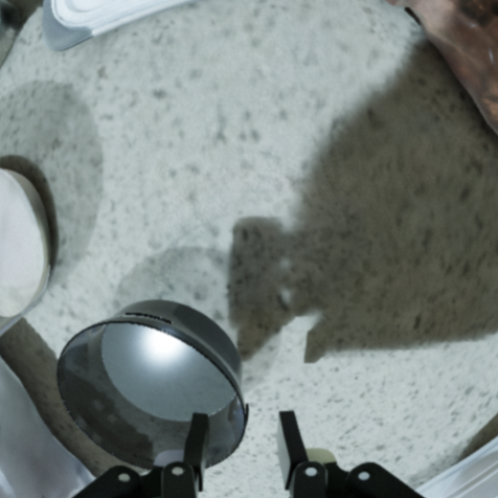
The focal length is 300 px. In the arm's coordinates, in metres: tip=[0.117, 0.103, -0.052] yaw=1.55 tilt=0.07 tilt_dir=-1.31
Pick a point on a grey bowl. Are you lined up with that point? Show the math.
Grey bowl: pixel (181, 371)
Spot straight below the gripper: (243, 418)
Gap right in the picture ≈ -0.041 m
Gap up in the picture ≈ 0.003 m
Picture right, in the arm's axes = (cos(yaw), sin(yaw)) = (cos(1.55), sin(1.55)) = (0.021, 1.000)
Picture up, in the arm's axes = (-sin(yaw), cos(yaw)) = (-1.000, 0.021)
Move = gap right × picture right + gap up × picture up = -0.041 × (0.021, 1.000) + 0.003 × (-1.000, 0.021) = (-0.004, -0.041) m
Target = tip + move = (0.117, 0.103) + (-0.004, -0.041) = (0.113, 0.062) m
Length of the move = √((-0.004)² + (-0.041)²) = 0.041 m
Lined up (within 0.02 m)? 0.041 ≥ 0.02, so no
